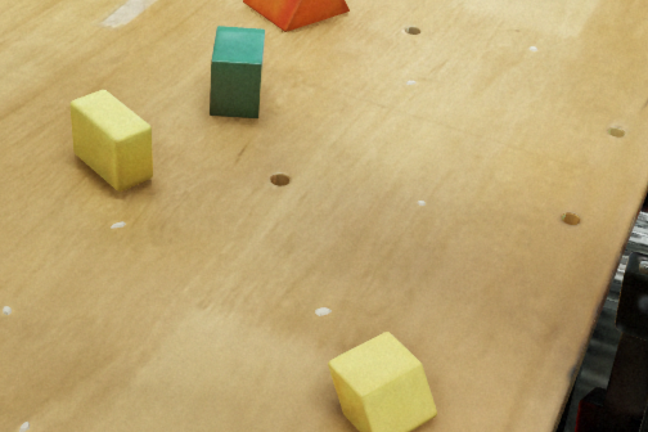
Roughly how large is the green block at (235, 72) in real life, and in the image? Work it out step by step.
Real size ≈ 4.5 cm
Opposite edges: (233, 116), (239, 27)
Size in pixels = √((239 − 233)² + (116 − 27)²) = 89 px
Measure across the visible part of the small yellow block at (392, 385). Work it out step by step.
Real size ≈ 3.2 cm
Opposite edges: (342, 411), (424, 369)
Size in pixels = √((424 − 342)² + (411 − 369)²) = 92 px
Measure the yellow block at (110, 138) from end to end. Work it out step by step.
Real size ≈ 4.7 cm
Opposite edges: (70, 103), (152, 174)
Size in pixels = √((152 − 70)² + (174 − 103)²) = 108 px
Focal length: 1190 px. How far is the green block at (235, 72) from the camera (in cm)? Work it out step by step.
Depth = focal length × real size ÷ size in pixels = 1190 × 4.5 ÷ 89 = 60.2 cm
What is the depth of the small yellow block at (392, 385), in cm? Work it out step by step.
Depth = focal length × real size ÷ size in pixels = 1190 × 3.2 ÷ 92 = 41.4 cm
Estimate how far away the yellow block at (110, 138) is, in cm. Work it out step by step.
Depth = focal length × real size ÷ size in pixels = 1190 × 4.7 ÷ 108 = 51.8 cm
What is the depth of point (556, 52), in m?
0.665
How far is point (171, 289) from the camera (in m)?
0.469
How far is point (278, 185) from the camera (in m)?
0.544
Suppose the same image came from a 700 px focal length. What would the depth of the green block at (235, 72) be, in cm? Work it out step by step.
Depth = focal length × real size ÷ size in pixels = 700 × 4.5 ÷ 89 = 35.4 cm
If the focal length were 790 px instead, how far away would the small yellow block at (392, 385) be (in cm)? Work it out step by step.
Depth = focal length × real size ÷ size in pixels = 790 × 3.2 ÷ 92 = 27.5 cm
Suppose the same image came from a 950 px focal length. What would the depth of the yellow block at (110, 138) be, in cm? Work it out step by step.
Depth = focal length × real size ÷ size in pixels = 950 × 4.7 ÷ 108 = 41.3 cm
